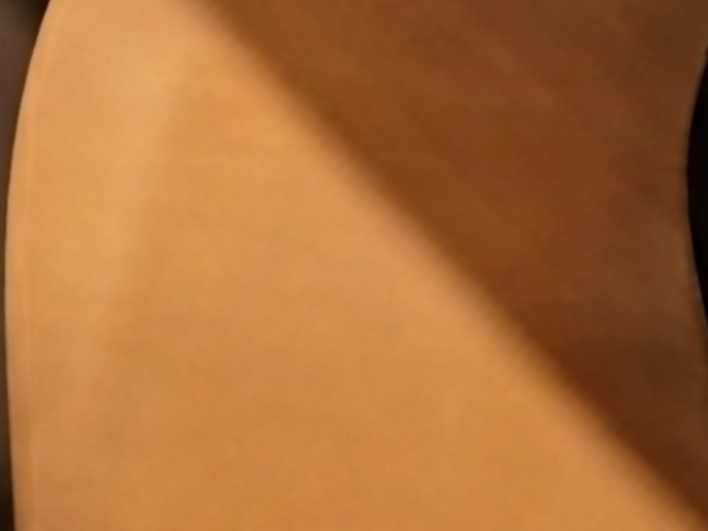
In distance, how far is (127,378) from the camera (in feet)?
0.42

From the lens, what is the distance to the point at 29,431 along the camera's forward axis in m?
0.13

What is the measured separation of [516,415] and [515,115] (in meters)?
0.03

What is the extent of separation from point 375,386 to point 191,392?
0.02 m

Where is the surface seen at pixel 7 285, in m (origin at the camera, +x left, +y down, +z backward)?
(0.035, 0.002, -0.132)

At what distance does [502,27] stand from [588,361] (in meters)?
0.04

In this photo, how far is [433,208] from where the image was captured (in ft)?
0.43

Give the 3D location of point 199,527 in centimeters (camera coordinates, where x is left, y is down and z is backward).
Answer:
(1.5, 2.5, -12.6)

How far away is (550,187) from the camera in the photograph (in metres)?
0.13

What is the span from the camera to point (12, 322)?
0.430 ft

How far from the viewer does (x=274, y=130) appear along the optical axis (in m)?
0.13

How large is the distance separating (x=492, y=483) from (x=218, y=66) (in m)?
0.05

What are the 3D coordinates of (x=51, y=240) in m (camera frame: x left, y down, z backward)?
(0.031, -0.003, -0.132)

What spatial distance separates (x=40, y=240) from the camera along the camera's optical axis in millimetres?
132

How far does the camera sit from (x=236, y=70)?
0.14 metres

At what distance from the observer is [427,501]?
127mm

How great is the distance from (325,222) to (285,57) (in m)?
0.02
